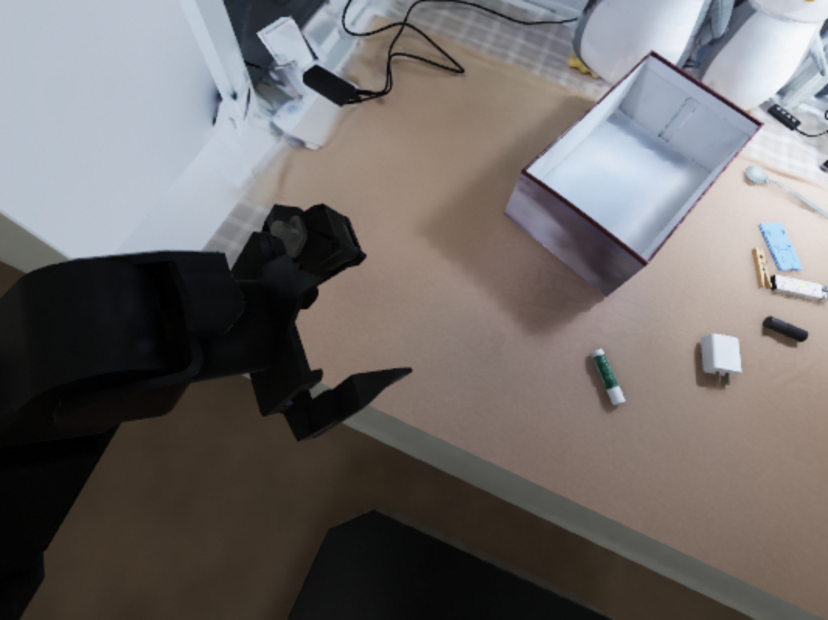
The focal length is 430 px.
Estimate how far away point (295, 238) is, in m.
0.196
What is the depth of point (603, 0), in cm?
67.2
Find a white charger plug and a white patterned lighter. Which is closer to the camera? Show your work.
White charger plug: at (713, 345), depth ≈ 55.2 cm
White patterned lighter: at (822, 292), depth ≈ 61.1 cm
Depths: 55.2 < 61.1
Closer: white charger plug
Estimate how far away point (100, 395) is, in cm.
18.4
